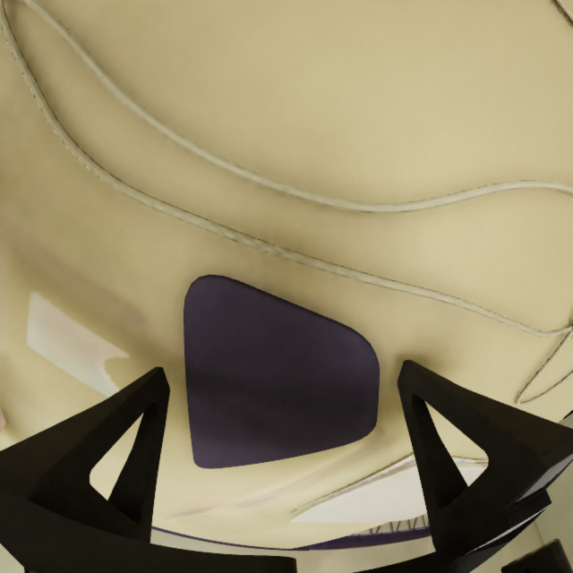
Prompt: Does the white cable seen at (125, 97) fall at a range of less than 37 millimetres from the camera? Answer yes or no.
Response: No.

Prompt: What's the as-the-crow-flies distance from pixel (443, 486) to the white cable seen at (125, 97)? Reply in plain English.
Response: I'd say 164 millimetres.

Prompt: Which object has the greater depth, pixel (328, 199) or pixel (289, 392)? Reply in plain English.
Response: I think pixel (289, 392).

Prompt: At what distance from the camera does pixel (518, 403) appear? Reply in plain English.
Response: Its depth is about 155 millimetres.

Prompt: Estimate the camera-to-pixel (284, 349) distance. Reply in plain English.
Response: Approximately 109 millimetres.

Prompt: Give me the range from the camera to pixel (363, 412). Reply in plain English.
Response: Around 136 millimetres.

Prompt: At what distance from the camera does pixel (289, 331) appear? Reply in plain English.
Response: It's 105 millimetres away.

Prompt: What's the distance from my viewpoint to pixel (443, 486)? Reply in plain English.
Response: It's about 76 millimetres away.

